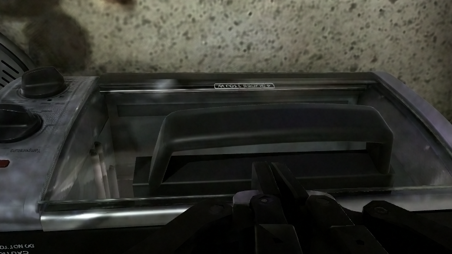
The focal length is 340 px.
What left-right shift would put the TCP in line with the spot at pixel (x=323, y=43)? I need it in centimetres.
right by 9.8
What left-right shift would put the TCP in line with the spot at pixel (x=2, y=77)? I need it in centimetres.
left by 25.9
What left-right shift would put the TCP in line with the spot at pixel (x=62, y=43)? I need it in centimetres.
left by 19.0
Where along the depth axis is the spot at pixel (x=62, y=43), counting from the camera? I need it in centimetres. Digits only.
36.4
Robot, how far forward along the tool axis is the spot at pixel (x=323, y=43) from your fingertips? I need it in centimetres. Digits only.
24.2
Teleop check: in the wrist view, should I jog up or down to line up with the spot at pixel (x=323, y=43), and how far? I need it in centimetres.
up by 5.2
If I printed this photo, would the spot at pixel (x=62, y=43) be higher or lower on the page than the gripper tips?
higher
